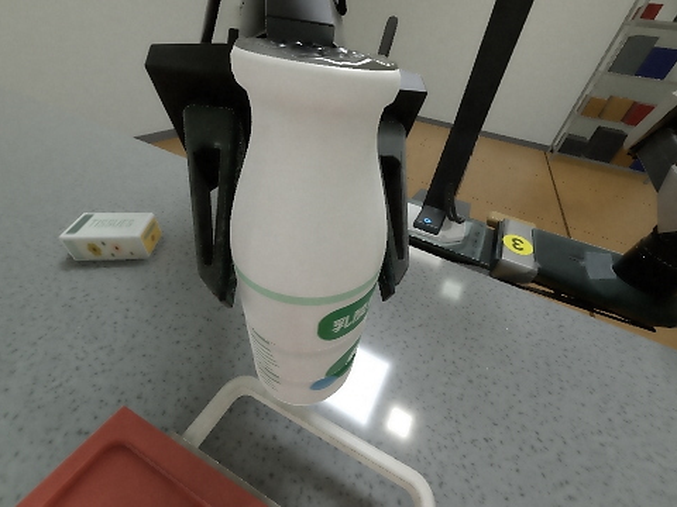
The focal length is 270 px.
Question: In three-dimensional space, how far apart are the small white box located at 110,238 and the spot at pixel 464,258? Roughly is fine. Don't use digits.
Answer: twenty inches

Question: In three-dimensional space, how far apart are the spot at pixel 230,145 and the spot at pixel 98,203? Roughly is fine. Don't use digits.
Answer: eighteen inches

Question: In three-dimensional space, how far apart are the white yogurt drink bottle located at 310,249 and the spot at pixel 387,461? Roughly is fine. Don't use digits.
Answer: six inches

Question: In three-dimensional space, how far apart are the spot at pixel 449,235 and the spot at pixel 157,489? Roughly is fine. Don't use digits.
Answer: nineteen inches

